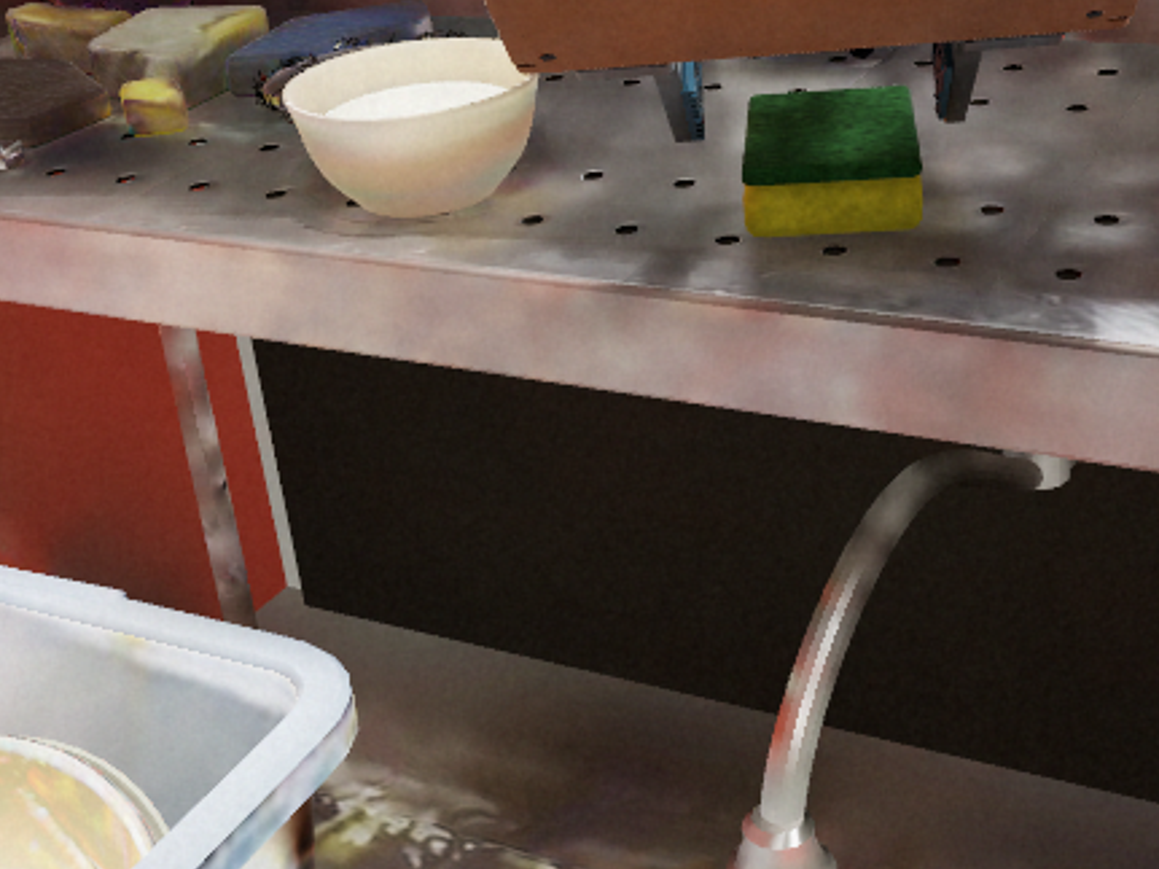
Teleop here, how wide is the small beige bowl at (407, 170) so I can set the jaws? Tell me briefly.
Best guess: 0.078 metres.
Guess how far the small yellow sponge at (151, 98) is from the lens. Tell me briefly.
0.744 metres.
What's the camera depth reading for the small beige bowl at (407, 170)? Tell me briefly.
It's roughly 0.610 metres from the lens.
